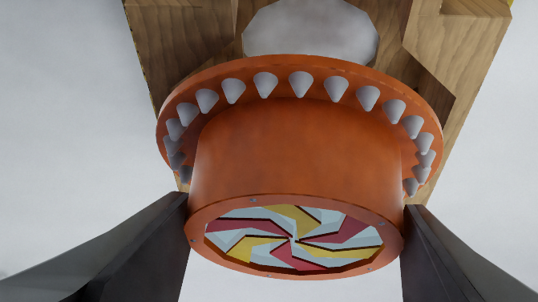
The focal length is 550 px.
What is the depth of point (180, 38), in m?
0.137
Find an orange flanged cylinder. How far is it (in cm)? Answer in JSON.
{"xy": [254, 174], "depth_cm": 12.2}
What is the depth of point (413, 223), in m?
0.135
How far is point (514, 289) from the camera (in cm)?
9.4
